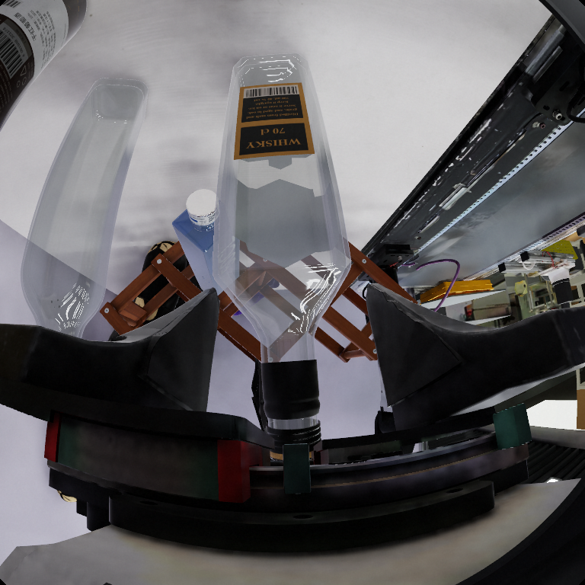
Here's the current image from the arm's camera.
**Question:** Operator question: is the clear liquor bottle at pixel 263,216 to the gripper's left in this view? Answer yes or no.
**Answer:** yes

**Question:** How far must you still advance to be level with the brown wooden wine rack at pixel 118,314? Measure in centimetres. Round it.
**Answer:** around 8 cm

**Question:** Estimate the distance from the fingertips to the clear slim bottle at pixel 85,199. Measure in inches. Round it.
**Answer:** around 5 in

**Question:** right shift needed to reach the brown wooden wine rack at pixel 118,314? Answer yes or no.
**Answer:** no

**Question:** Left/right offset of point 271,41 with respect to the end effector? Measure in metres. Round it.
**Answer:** 0.01 m left

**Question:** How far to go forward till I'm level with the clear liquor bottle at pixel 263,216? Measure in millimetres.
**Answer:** around 15 mm

